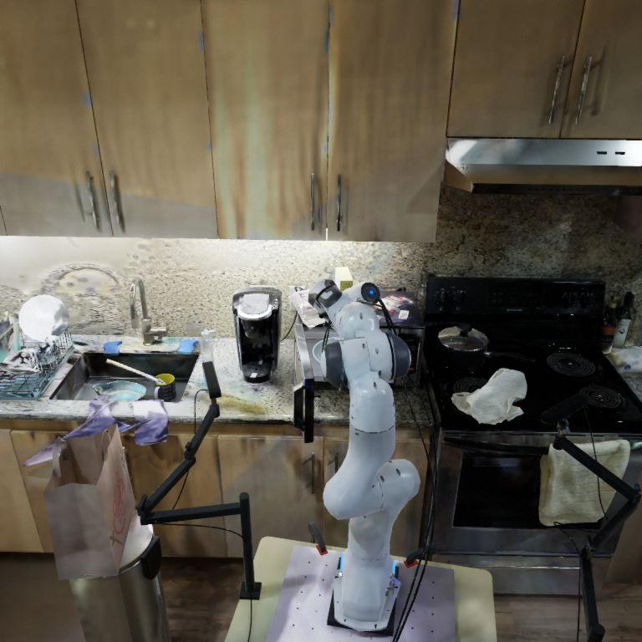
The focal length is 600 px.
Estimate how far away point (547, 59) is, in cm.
190.1
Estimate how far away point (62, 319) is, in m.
2.557
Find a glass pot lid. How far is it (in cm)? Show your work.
Location: (451, 339)
Edges: (438, 337), (487, 337)
Apparent span = 487 - 438 = 49 px
Physical span: about 20.2 cm
Depth = focal length * physical span / apparent span = 600 * 20.2 / 49 = 247.3 cm
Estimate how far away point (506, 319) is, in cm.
255.3
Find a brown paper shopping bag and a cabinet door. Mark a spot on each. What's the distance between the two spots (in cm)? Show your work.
Brown paper shopping bag: at (91, 517), depth: about 173.1 cm
Cabinet door: at (257, 176), depth: about 210.0 cm
Difference across the image: about 116.1 cm
Depth difference = 210.0 - 173.1 = 36.9 cm
Straight-line distance = sqrt(difference across the image^2 + depth difference^2) = sqrt(116.1^2 + 36.9^2) = 121.8 cm
